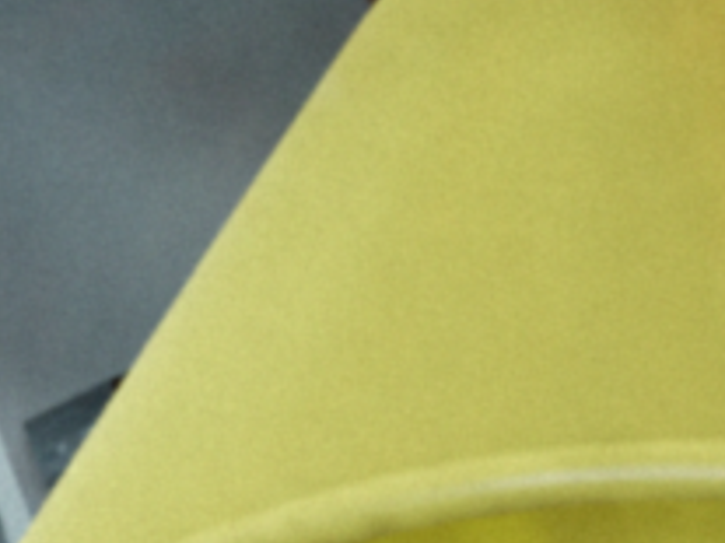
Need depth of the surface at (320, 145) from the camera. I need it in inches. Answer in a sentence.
Measured from the camera, the surface at (320, 145) is 4 in away.
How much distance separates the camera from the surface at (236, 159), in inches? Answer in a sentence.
The photo places the surface at (236, 159) at a depth of 12 in.
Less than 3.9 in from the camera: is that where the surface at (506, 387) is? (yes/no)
Yes.
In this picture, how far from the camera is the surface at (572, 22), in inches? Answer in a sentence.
In camera coordinates, the surface at (572, 22) has a depth of 4 in.
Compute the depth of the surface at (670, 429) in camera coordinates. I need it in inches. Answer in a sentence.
From the lens, the surface at (670, 429) is about 2 in away.
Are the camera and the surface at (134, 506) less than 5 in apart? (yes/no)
Yes.
